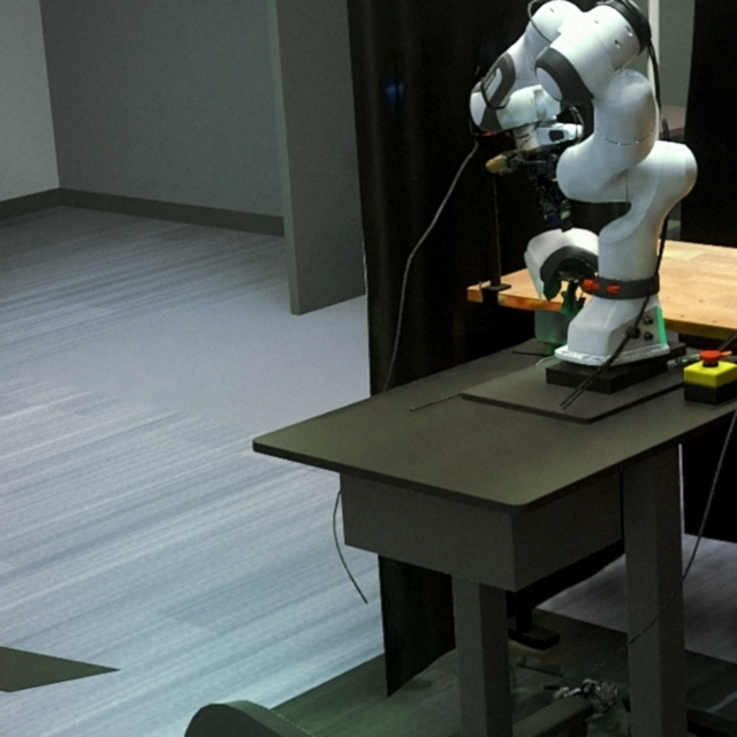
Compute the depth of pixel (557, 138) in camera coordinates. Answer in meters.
~4.07 meters.
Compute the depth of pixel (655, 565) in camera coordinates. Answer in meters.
~3.70 meters.
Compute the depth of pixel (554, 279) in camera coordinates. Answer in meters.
~4.13 meters.
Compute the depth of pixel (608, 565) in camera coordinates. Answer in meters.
~5.34 meters.
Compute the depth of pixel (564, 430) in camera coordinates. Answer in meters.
~3.70 meters.
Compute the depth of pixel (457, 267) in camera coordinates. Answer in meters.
~4.71 meters.
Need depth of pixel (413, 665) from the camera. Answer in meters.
~4.75 meters.
